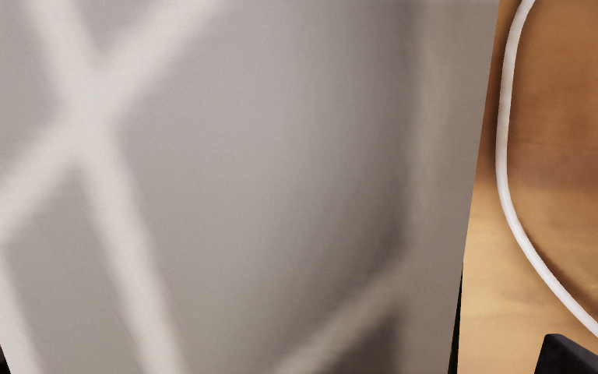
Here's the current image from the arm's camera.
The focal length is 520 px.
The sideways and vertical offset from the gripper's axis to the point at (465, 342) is 9.0 cm to the right and 12.9 cm down.
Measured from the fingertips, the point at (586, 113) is 23.1 cm away.
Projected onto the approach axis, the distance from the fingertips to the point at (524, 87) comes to 18.2 cm.
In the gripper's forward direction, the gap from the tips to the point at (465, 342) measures 14.1 cm.
